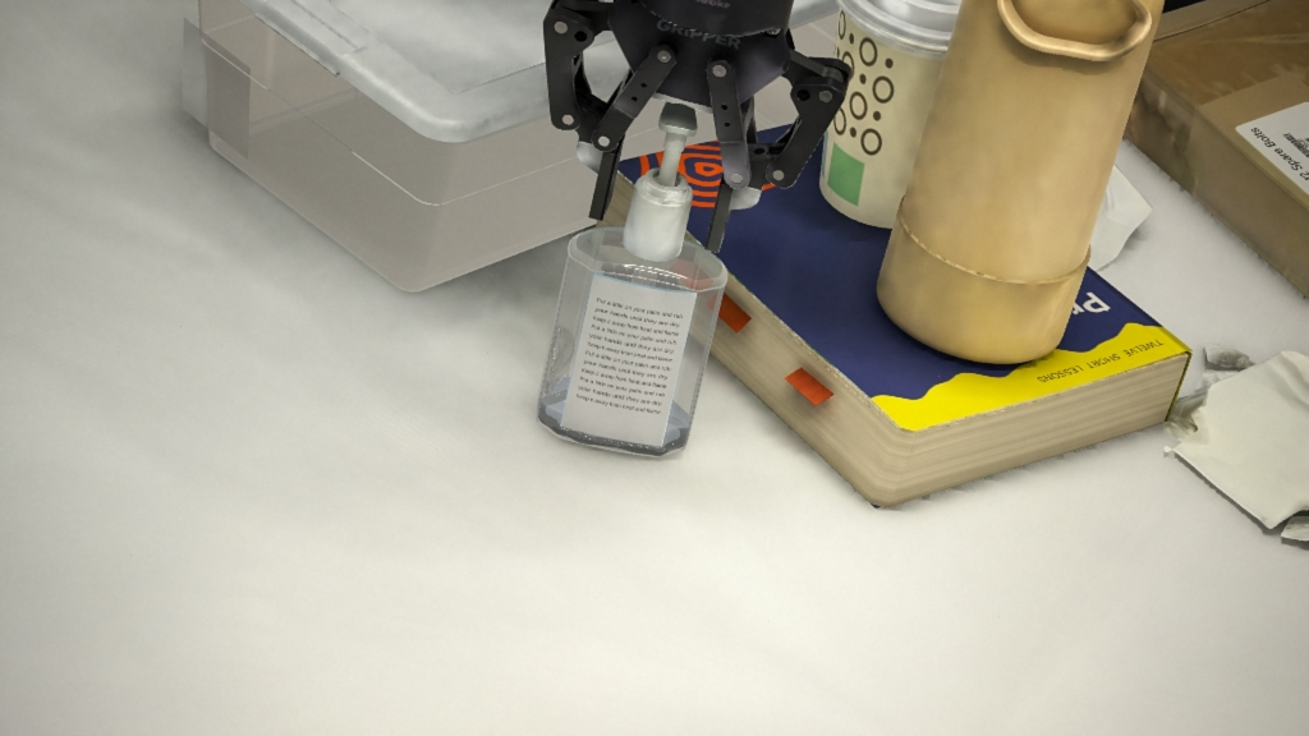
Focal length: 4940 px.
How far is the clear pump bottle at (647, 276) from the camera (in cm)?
228.5
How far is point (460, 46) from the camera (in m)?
2.37
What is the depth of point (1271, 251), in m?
2.57
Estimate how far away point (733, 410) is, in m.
2.37
